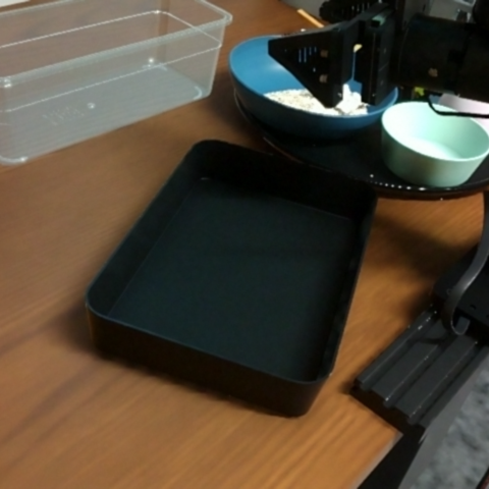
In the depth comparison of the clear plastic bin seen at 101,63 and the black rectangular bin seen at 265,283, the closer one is the black rectangular bin.
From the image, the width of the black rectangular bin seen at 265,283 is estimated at 18.9 cm.
